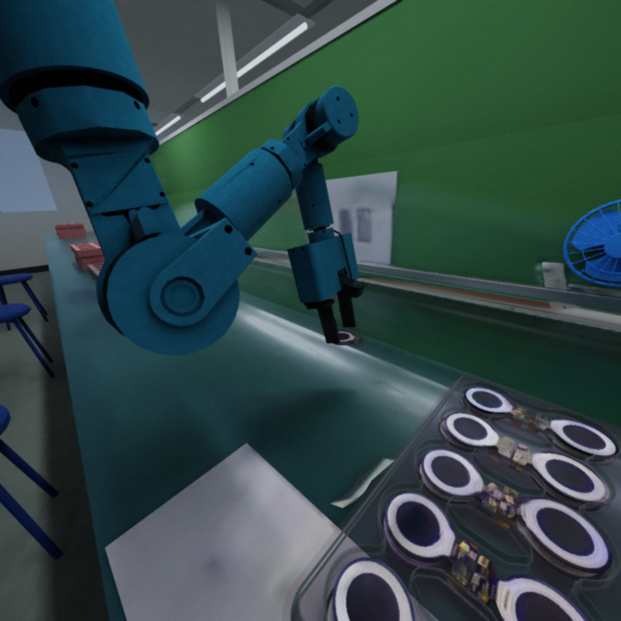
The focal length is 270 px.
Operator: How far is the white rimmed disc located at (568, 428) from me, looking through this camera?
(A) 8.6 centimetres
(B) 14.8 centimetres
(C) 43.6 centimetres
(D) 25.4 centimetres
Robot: (D) 25.4 centimetres
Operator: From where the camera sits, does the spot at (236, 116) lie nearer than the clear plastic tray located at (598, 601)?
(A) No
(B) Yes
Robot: (A) No
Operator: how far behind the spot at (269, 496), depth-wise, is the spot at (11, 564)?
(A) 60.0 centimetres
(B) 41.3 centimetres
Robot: (A) 60.0 centimetres
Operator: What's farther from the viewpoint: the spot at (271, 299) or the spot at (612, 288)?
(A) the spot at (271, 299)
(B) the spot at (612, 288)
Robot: (A) the spot at (271, 299)
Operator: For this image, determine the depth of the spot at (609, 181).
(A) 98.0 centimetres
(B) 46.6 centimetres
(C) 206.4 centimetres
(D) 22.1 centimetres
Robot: (B) 46.6 centimetres
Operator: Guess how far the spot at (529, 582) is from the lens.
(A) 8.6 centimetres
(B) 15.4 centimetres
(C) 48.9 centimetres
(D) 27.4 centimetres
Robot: (B) 15.4 centimetres
